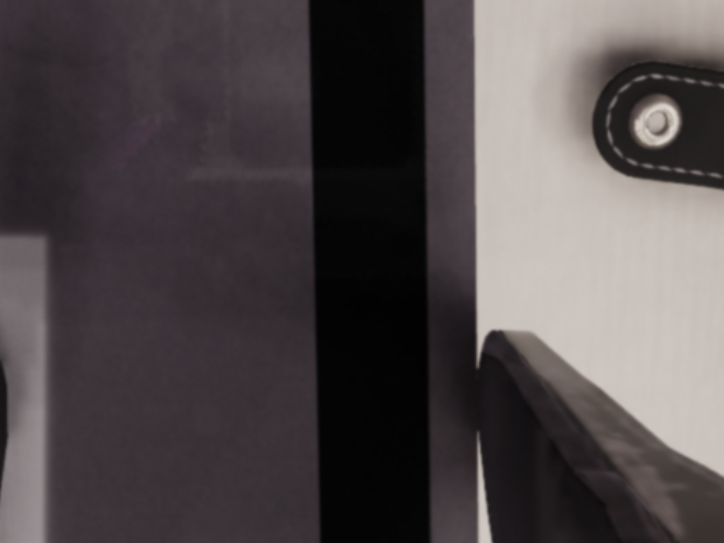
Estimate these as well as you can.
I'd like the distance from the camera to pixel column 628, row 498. 0.099 m.
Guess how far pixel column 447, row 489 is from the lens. 0.155 m.
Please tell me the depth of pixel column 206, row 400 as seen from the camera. 0.152 m.
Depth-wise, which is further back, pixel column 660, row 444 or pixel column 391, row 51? Pixel column 391, row 51.
